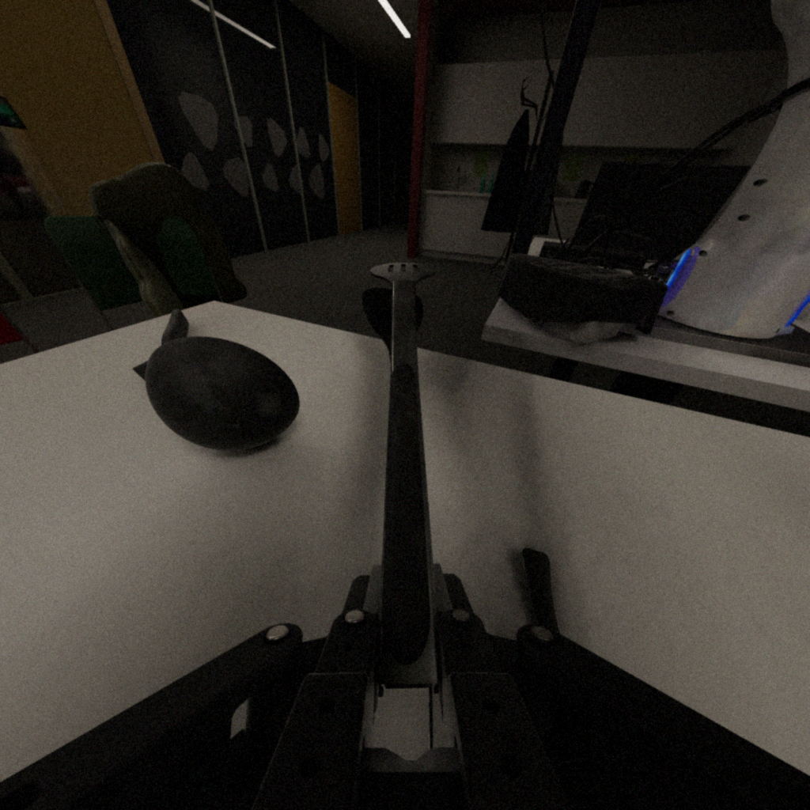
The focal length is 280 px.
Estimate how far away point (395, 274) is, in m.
0.245
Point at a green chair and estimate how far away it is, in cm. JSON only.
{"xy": [118, 291], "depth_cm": 95.8}
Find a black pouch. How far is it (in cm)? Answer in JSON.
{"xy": [562, 295], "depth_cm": 34.8}
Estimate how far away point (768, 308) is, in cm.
35.1
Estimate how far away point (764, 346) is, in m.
0.355
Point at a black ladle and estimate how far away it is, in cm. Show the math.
Location: (226, 415)
Edges: (184, 438), (245, 346)
Span in pixels = sqrt((245 - 184)**2 + (438 - 346)**2) = 110 px
Real span ~ 6.8 cm
Depth = focal length * real span / span in pixels = 280 * 6.8 / 110 = 17.3 cm
